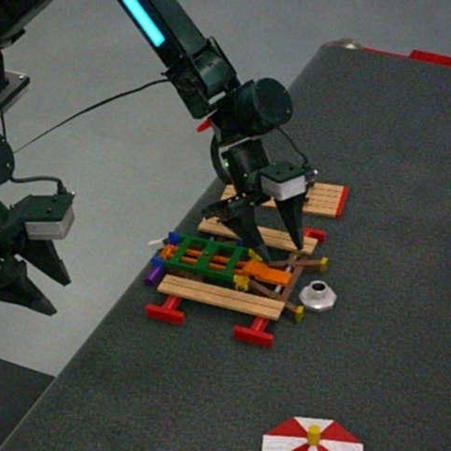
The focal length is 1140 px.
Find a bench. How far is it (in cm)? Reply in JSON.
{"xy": [249, 300], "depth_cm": 146.2}
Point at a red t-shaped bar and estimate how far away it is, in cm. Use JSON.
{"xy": [152, 312], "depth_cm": 147.0}
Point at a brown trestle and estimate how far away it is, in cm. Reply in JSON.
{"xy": [297, 270], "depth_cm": 152.7}
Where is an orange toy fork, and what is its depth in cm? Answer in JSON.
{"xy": [273, 278], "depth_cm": 150.5}
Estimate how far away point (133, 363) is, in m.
1.411
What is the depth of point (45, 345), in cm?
260.6
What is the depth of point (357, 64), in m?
2.002
